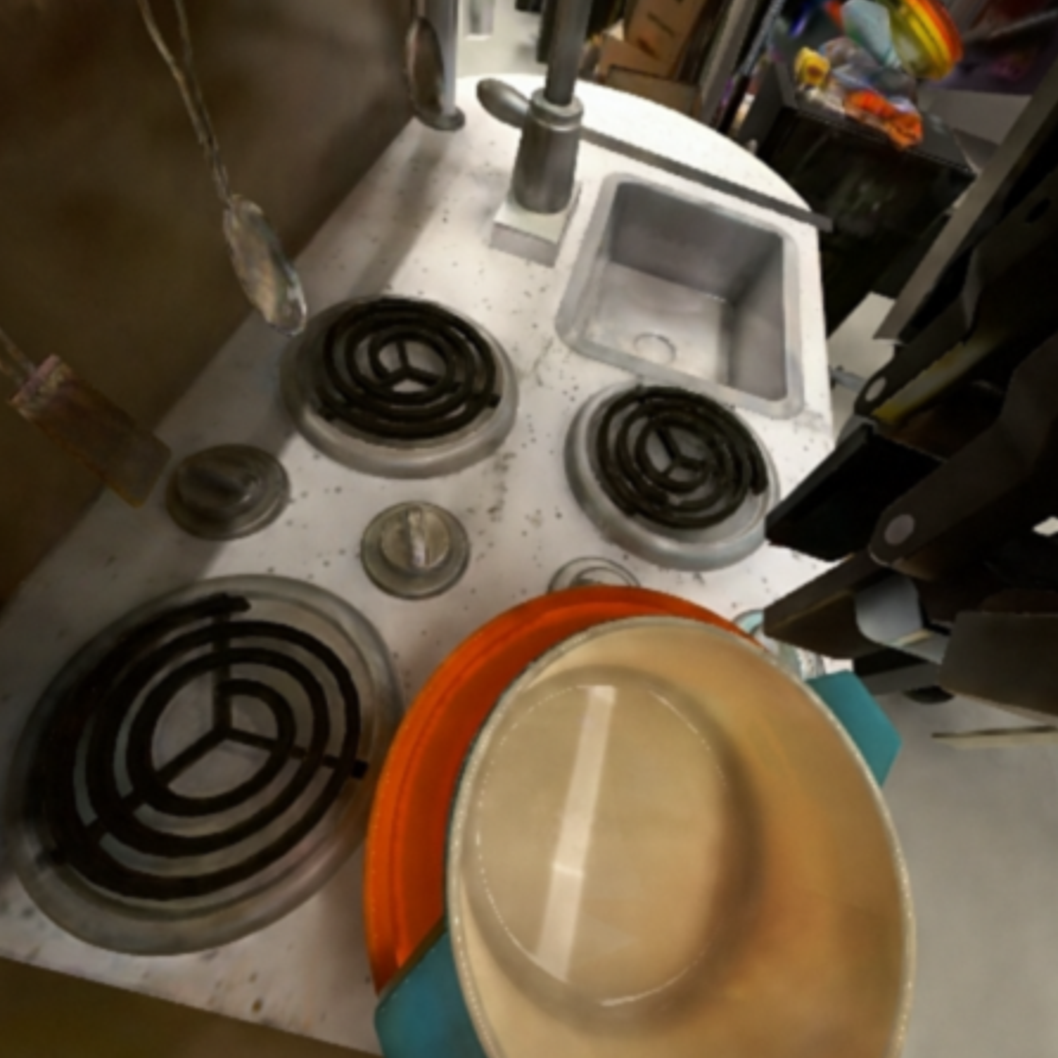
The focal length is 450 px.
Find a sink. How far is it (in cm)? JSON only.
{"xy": [722, 323], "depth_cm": 45.5}
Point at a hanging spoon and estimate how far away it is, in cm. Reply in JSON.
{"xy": [250, 255], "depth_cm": 17.4}
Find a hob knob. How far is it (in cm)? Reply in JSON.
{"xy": [202, 489], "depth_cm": 20.9}
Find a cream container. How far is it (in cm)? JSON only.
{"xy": [696, 855], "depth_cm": 16.9}
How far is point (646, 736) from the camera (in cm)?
18.2
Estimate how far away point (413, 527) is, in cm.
20.9
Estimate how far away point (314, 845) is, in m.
0.165
